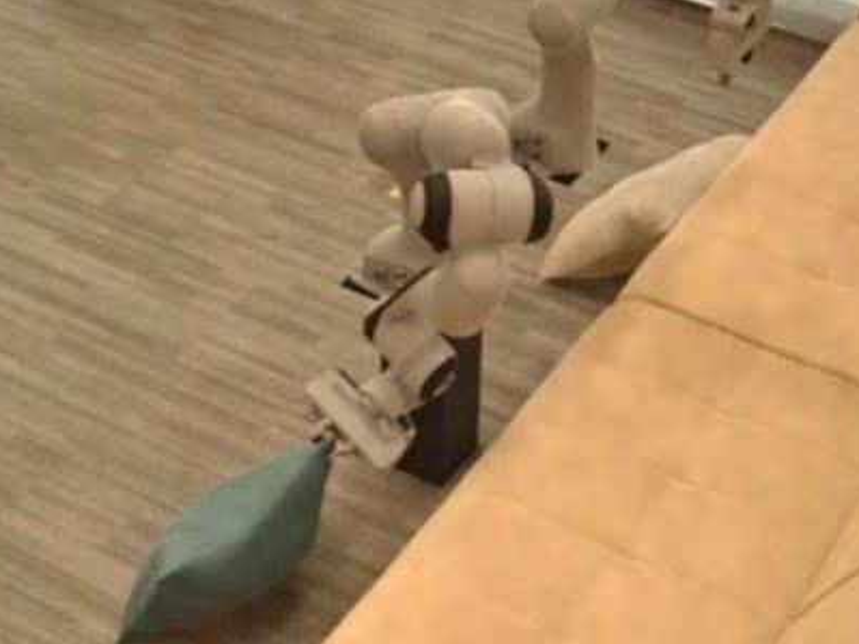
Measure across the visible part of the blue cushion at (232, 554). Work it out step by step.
True span ≈ 19.4 cm
Edges: (202, 495), (254, 597)
Span in the image = √((254 - 202)² + (597 - 495)²) = 114 px
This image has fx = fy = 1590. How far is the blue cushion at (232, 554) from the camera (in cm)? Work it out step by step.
Distance = focal length · true span / span in the image = 1590 · 19.4 / 114 = 270.6 cm
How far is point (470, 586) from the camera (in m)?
2.438
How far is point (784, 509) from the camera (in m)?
2.572
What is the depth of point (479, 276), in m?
2.385
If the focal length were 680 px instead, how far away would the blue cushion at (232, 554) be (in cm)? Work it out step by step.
Distance = focal length · true span / span in the image = 680 · 19.4 / 114 = 115.7 cm
